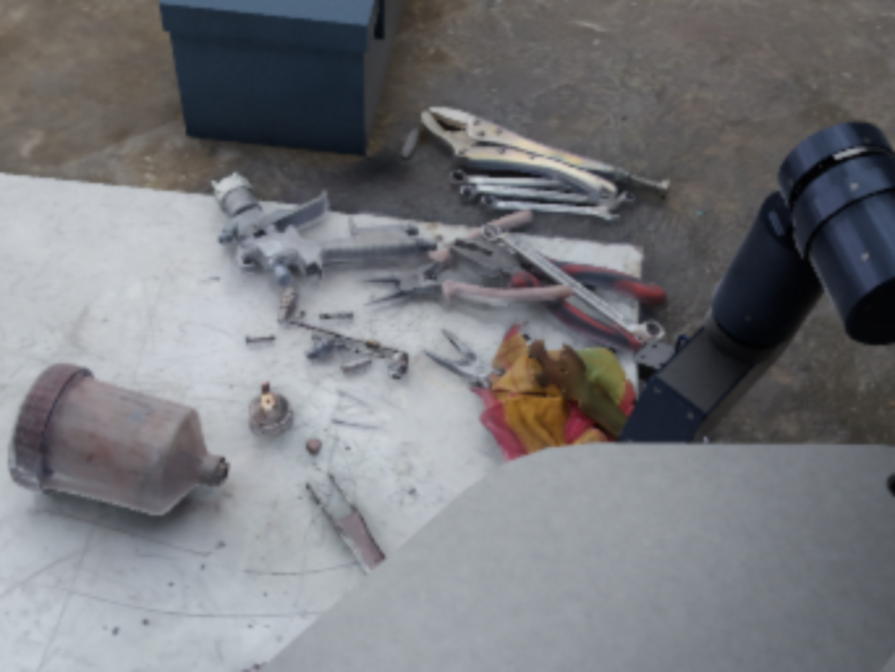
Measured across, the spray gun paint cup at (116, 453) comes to 8.2 cm.
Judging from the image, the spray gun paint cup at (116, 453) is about 13.0 cm long.
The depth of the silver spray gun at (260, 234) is 102.0 cm.
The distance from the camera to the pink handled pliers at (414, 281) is 100.5 cm.
